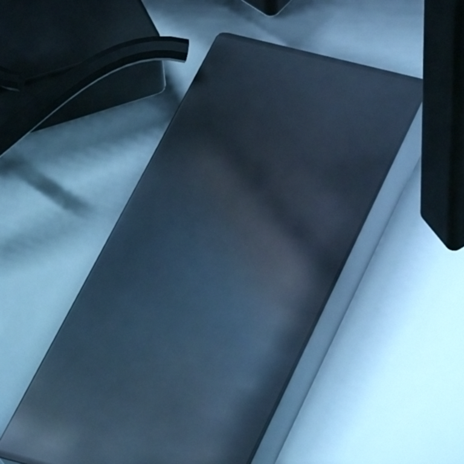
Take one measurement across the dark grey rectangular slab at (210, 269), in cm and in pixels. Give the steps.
Actual size ≈ 6.2 cm
Edges: (117, 220), (334, 336)
Size in pixels = √((334 - 117)² + (336 - 220)²) = 246 px
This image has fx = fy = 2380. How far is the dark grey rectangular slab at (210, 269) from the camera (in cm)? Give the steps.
Depth = focal length × actual size / size in pixels = 2380 × 6.2 / 246 = 60.0 cm
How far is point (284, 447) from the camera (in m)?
0.591
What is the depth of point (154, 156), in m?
0.612
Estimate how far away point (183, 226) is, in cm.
60.2
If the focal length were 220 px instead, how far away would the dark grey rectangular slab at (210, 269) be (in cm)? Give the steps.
Depth = focal length × actual size / size in pixels = 220 × 6.2 / 246 = 5.5 cm
